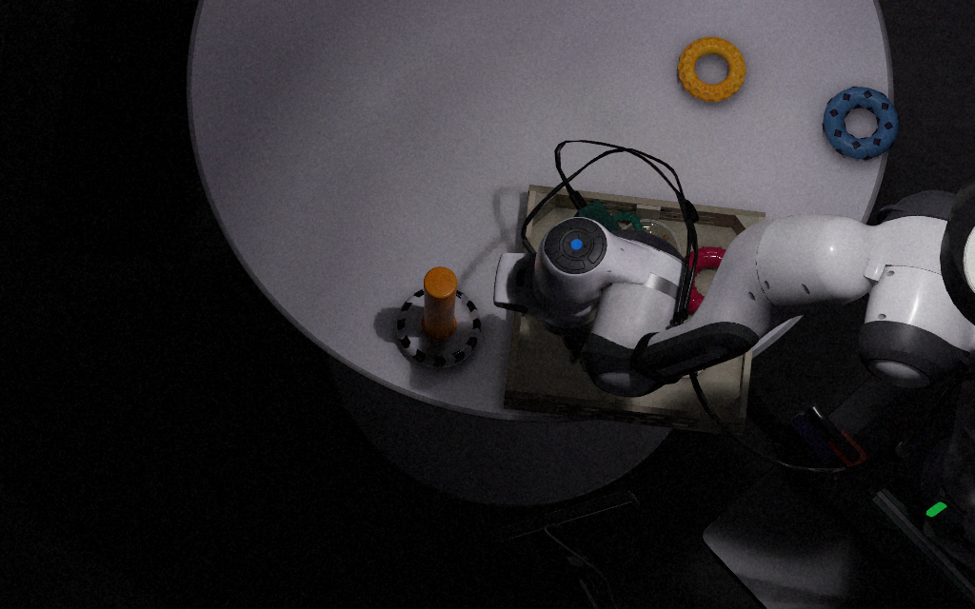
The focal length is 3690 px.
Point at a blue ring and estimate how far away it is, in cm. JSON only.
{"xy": [837, 140], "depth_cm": 469.8}
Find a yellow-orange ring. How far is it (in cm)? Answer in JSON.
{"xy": [703, 94], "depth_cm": 471.9}
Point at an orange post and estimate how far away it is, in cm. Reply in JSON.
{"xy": [429, 314], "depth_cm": 452.5}
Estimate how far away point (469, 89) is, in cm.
473.5
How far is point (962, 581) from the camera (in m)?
4.509
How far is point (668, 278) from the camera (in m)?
4.186
